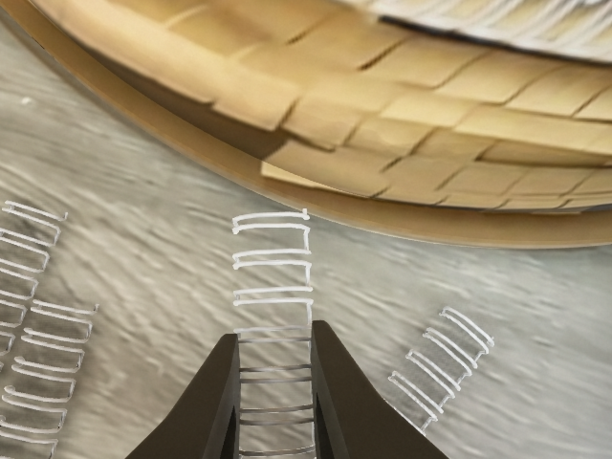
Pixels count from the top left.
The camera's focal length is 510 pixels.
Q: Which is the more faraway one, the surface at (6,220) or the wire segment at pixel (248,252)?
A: The surface at (6,220)
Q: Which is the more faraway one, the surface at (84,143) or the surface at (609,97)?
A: The surface at (84,143)
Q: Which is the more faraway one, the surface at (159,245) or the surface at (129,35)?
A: The surface at (159,245)
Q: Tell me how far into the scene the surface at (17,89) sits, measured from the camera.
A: 170 mm
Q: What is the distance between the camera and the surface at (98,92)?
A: 157 mm
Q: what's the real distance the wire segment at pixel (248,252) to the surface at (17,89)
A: 112 mm
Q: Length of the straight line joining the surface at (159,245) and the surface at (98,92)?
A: 50 mm
